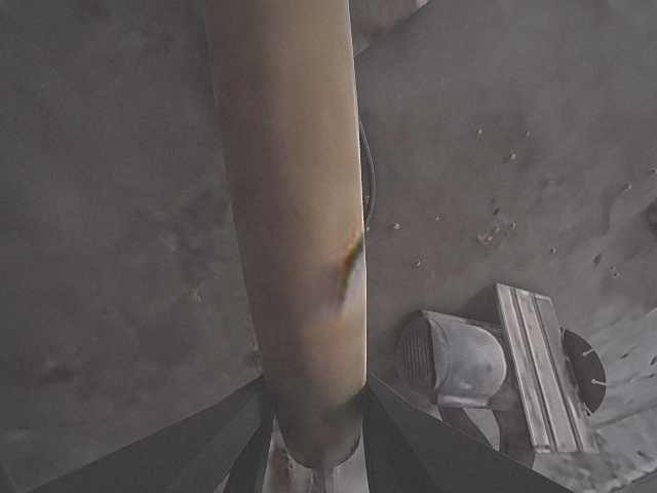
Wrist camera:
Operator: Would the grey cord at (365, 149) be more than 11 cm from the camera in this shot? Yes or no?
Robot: Yes.
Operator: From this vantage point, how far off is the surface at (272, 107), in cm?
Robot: 6.0 cm.
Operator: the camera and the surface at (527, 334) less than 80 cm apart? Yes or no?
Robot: Yes.
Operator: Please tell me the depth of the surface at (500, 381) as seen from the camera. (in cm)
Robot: 31.6 cm.
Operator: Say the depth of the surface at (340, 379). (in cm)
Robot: 7.9 cm.
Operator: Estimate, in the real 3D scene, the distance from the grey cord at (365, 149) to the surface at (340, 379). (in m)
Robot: 0.199 m.
